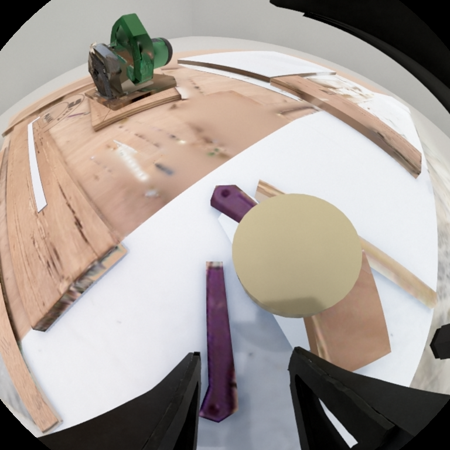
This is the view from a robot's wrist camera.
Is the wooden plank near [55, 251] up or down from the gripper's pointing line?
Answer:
To aim directly at the wooden plank near [55, 251], the end effector must shift, in its own frame, up.
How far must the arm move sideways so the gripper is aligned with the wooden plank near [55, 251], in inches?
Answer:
7.1 in to the left, roughly.
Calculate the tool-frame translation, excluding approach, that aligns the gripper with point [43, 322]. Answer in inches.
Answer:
The alignment correction needed for point [43, 322] in the gripper's frame is 7.0 in to the left and 1.3 in down.
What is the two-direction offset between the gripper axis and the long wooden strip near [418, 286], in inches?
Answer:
The in-plane displacement from the gripper axis to the long wooden strip near [418, 286] amounts to 8.6 in to the right and 0.7 in down.
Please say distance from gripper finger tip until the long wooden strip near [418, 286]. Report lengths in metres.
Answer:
My estimate: 0.229 m.
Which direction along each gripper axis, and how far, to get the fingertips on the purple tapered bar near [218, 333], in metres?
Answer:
You'd move 0.015 m to the left, 0.023 m down and 0.052 m forward.
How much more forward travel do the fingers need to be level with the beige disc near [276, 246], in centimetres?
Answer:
About 6.8 cm along the axis.
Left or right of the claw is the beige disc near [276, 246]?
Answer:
I'm going with right.
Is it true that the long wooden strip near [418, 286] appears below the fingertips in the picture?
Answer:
No.
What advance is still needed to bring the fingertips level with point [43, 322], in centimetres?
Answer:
3.1 cm or so.
